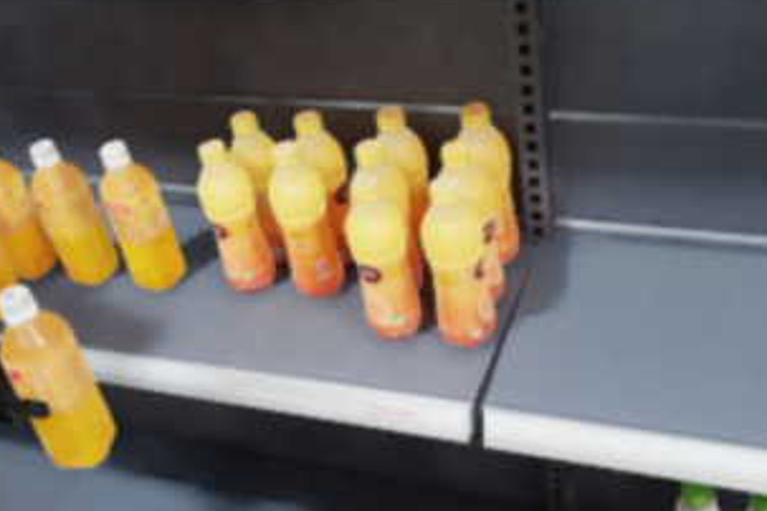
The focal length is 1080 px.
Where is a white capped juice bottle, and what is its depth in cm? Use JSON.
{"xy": [56, 201], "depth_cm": 139.1}
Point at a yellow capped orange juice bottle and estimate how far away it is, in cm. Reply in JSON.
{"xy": [244, 249], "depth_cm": 134.2}
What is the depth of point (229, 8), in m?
1.320
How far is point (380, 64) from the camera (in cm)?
128.4
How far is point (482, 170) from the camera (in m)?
1.227
